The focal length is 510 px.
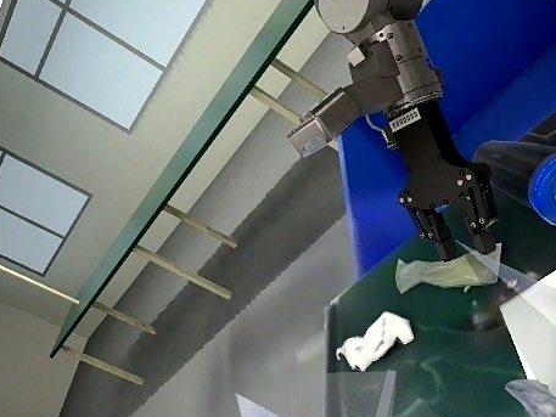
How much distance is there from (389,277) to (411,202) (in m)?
0.269

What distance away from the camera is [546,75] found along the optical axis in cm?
132.3

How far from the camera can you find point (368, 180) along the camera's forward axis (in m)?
1.253

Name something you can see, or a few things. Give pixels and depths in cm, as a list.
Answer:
- crumpled white tissue (391, 326): 68.3 cm

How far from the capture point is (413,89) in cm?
48.3

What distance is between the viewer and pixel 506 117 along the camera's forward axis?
4.497 ft

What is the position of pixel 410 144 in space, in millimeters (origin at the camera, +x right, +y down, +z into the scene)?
(128, -62, 503)

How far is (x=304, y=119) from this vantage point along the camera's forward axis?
428mm

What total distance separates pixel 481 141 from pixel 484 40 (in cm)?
25.7

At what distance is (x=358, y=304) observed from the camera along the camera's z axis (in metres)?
0.795

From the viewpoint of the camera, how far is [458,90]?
143.3 cm

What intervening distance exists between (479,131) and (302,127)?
1.145 m

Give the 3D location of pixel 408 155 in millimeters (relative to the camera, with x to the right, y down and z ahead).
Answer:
(127, -52, 508)

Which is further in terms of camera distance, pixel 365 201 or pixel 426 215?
pixel 365 201

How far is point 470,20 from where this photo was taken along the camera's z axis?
131.6 cm

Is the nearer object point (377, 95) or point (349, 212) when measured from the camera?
point (377, 95)

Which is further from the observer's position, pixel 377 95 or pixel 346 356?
pixel 346 356

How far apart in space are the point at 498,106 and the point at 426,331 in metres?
0.972
